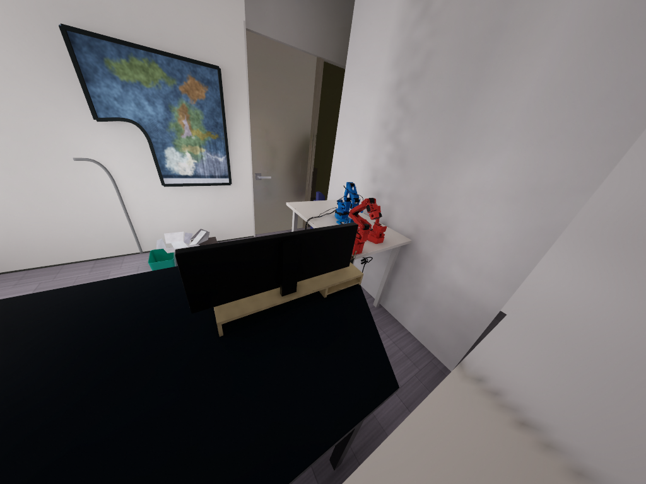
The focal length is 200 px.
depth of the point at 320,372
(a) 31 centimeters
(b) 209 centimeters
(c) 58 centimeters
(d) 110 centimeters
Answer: (c) 58 centimeters
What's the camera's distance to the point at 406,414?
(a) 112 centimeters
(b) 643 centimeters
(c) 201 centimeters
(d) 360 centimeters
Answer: (a) 112 centimeters
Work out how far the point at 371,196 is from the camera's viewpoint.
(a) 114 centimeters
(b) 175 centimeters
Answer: (b) 175 centimeters
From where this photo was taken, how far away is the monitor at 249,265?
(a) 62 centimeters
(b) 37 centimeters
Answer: (a) 62 centimeters
